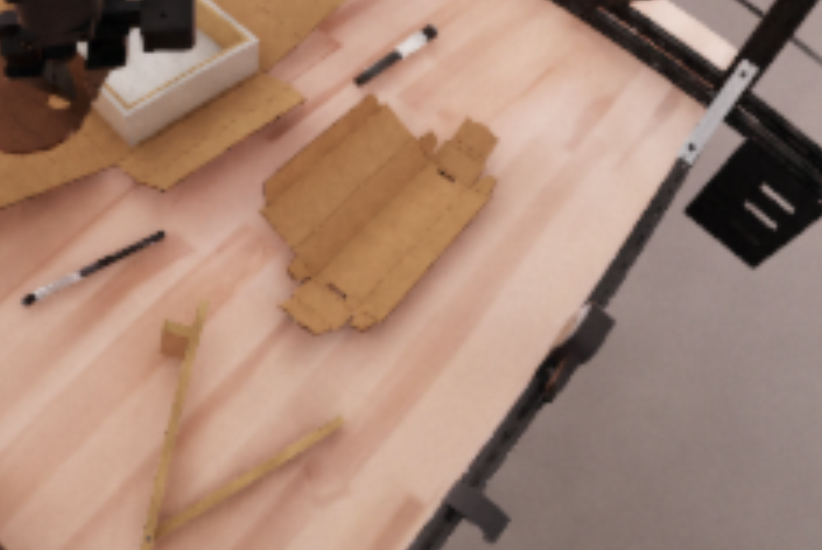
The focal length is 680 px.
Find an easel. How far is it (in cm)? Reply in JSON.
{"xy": [187, 338], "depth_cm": 43.9}
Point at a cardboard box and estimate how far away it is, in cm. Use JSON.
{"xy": [383, 194], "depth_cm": 60.0}
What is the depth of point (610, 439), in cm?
145.7
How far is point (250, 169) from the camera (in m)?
0.594
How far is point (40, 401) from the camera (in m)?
0.451
